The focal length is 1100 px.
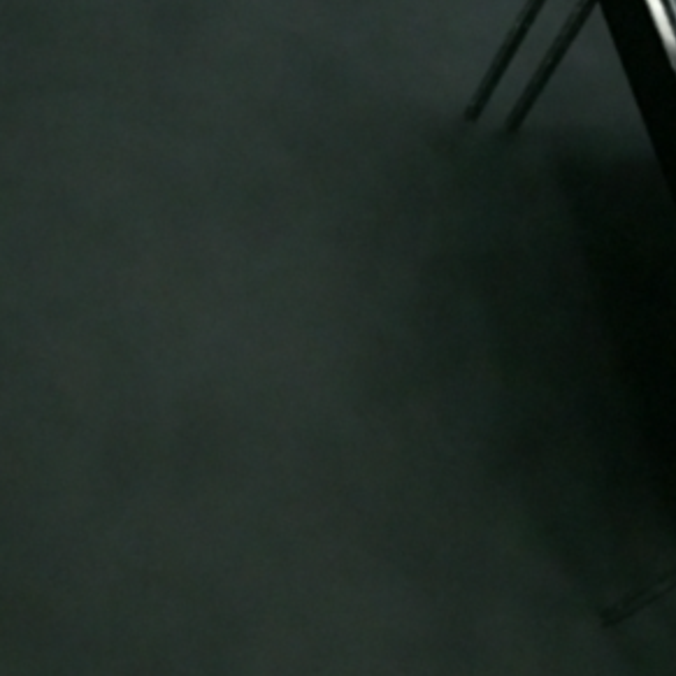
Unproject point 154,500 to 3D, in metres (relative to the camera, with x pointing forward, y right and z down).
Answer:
(2.145, -0.326, 0.288)

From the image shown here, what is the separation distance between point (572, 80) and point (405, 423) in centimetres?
120.2

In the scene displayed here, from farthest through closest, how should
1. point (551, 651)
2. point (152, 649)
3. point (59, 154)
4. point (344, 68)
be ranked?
point (344, 68)
point (59, 154)
point (551, 651)
point (152, 649)

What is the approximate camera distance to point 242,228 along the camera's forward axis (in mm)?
2465

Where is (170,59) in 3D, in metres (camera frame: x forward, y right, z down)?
(2.634, -0.397, -0.663)

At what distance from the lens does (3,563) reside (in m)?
2.035

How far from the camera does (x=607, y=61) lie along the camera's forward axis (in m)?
3.047

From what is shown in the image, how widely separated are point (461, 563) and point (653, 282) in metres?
0.916

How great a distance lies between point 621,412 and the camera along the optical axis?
2493 mm

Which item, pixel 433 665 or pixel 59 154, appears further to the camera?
pixel 59 154

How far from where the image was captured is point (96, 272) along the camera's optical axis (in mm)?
2328

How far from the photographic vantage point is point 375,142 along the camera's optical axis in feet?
8.782

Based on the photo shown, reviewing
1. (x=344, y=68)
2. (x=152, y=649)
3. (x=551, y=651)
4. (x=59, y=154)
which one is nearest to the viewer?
(x=152, y=649)

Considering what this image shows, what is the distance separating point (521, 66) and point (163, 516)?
5.113 ft

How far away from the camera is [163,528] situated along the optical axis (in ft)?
6.976

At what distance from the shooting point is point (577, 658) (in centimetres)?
220.2

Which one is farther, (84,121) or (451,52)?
(451,52)

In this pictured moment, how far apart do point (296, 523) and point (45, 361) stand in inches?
22.29

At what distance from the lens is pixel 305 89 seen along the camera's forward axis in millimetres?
2699

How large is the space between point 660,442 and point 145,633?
45.93 inches

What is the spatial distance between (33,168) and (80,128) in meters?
0.145

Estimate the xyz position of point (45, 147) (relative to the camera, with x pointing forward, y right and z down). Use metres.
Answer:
(2.434, -0.620, -0.412)

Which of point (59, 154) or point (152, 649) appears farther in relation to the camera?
point (59, 154)
